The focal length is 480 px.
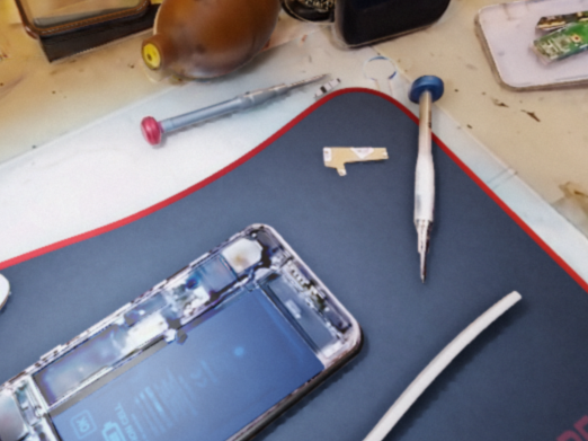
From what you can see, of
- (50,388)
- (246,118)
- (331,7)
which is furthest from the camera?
(331,7)

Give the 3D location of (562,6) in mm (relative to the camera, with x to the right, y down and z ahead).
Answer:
(164, -134, 356)

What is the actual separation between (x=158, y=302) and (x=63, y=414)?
6.2 cm

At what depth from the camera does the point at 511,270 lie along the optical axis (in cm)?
25.8

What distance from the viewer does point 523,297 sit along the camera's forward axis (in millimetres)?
251

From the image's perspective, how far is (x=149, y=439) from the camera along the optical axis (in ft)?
0.588

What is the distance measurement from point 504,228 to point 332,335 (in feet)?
0.365

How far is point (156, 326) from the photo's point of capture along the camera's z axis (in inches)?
7.98

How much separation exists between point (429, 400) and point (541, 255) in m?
0.098

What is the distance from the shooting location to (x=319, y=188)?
10.30 inches

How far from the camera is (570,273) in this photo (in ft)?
0.860

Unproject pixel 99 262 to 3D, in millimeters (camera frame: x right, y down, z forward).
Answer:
(-95, 21, 217)

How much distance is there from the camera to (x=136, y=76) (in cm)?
28.4

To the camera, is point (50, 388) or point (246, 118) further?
point (246, 118)

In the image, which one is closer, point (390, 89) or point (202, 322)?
point (202, 322)

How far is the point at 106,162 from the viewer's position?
0.819 ft

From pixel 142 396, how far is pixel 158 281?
0.055m

